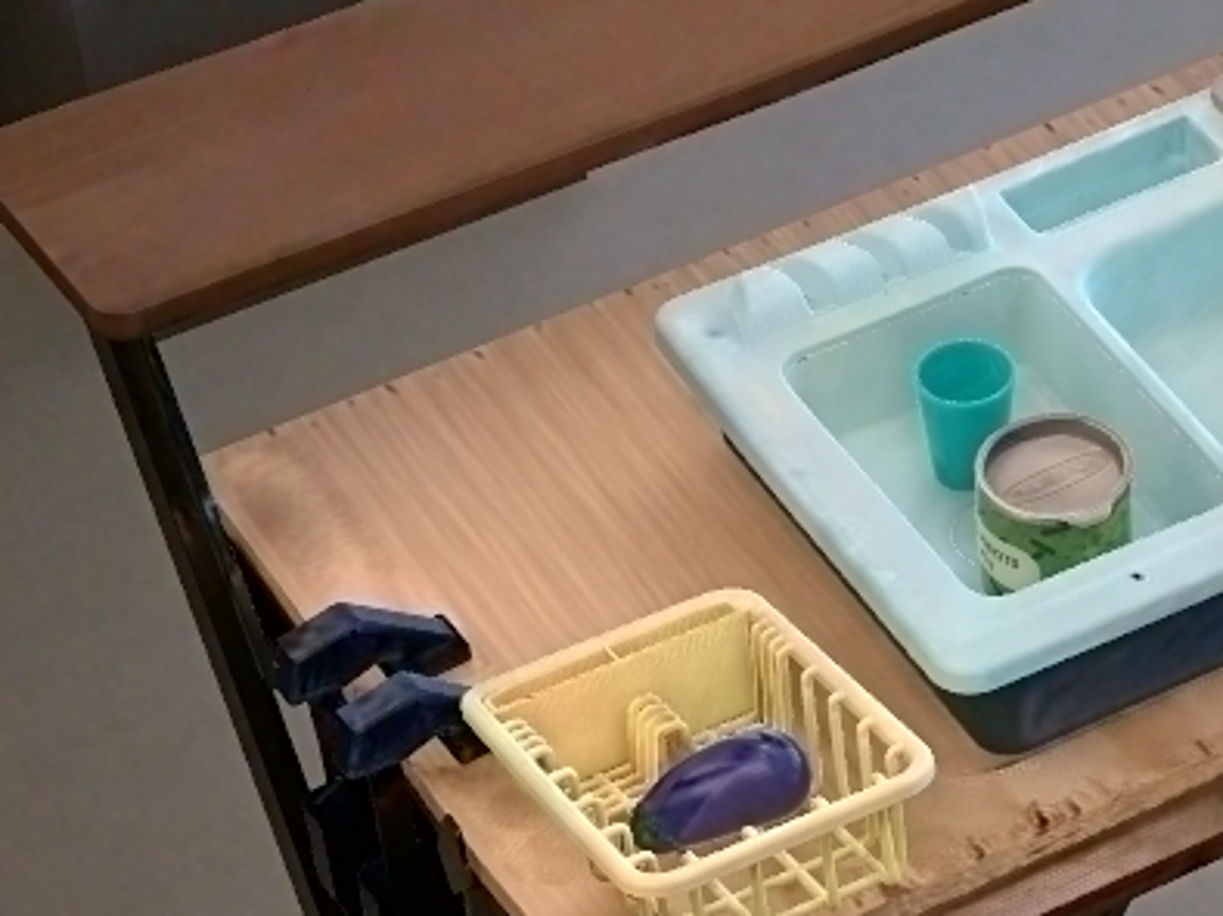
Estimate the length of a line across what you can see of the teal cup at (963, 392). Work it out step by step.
Actual span ≈ 6.4 cm
Edges: (963, 339), (963, 493)
Span in pixels = 493 - 339 = 154 px
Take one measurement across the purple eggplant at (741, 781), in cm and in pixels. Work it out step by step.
Actual span ≈ 7.2 cm
Edges: (630, 819), (806, 760)
Span in pixels = √((806 - 630)² + (819 - 760)²) = 186 px
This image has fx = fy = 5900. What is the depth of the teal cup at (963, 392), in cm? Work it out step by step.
Distance = focal length × actual span / span in pixels = 5900 × 6.4 / 154 = 245.2 cm
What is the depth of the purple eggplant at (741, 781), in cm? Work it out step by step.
Distance = focal length × actual span / span in pixels = 5900 × 7.2 / 186 = 228.4 cm
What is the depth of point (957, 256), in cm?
246.2
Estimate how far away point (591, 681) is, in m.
2.339
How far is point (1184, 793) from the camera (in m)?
2.362
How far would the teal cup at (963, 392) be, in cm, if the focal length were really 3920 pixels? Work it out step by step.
Distance = focal length × actual span / span in pixels = 3920 × 6.4 / 154 = 162.9 cm
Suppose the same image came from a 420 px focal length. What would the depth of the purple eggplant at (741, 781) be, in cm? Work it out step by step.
Distance = focal length × actual span / span in pixels = 420 × 7.2 / 186 = 16.3 cm
